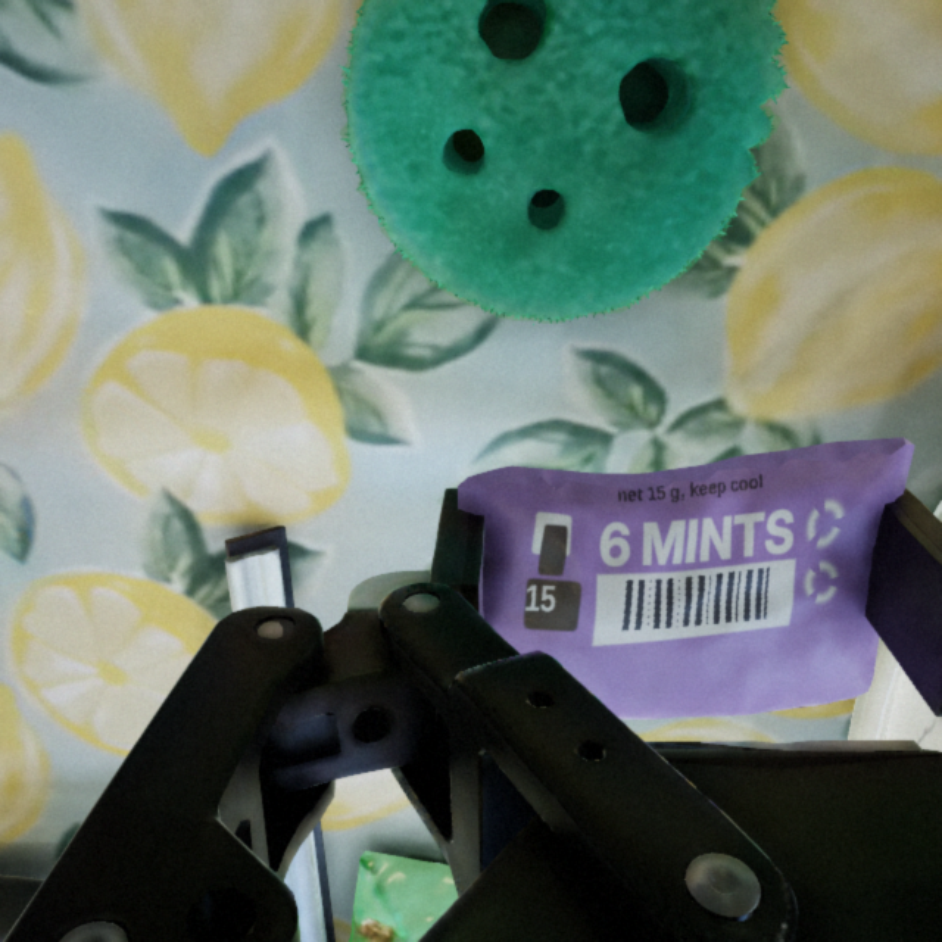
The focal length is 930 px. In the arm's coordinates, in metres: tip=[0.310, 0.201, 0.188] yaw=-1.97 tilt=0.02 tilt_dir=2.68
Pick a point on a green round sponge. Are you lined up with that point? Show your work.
Green round sponge: pixel (398, 144)
Spot straight below the gripper: (602, 362)
Offset right in the image: about -0.052 m
Offset up in the image: about 0.063 m
Image right, in the arm's axes = (cos(yaw), sin(yaw)) = (cos(-1.97), sin(-1.97)) = (-0.389, -0.921)
Image up, in the arm's axes = (-sin(yaw), cos(yaw)) = (0.921, -0.389)
Move = offset right * image right + offset up * image up = -0.052 * (-0.389, -0.921) + 0.063 * (0.921, -0.389) = (0.078, 0.023) m
New position = tip + move = (0.310, 0.201) + (0.078, 0.023) = (0.388, 0.224) m
Length of the move = sqrt(0.078^2 + 0.023^2) = 0.081 m
Lined up (within 0.02 m)? 0.081 >= 0.02, so no
